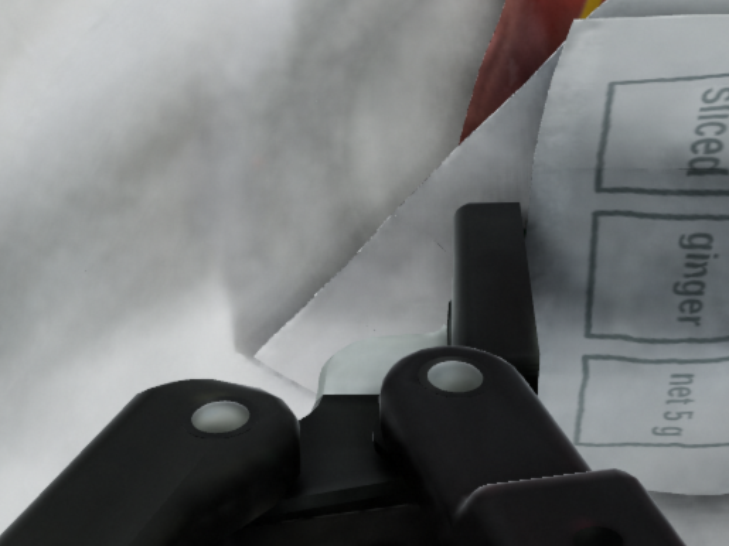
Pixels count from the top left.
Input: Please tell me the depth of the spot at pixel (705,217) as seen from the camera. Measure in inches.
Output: 6.4 in
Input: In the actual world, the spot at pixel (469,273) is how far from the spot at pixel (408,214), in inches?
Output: 1.1 in
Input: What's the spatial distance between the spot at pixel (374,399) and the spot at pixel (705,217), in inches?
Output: 1.9 in
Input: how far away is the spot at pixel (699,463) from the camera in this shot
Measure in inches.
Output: 7.5 in
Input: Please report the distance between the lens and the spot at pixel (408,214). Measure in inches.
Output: 6.8 in
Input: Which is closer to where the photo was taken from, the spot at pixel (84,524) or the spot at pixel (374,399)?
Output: The spot at pixel (84,524)
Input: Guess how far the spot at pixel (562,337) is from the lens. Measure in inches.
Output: 6.9 in
